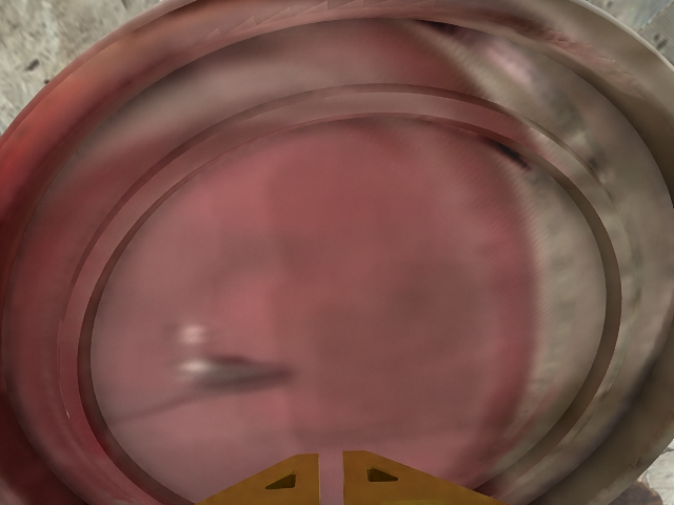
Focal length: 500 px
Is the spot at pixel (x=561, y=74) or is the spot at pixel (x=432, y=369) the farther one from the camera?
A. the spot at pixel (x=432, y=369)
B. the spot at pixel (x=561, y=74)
A
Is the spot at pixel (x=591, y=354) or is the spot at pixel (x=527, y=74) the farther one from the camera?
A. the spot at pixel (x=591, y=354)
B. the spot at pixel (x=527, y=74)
A
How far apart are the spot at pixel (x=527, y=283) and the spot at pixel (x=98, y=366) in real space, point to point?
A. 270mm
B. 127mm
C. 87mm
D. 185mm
C
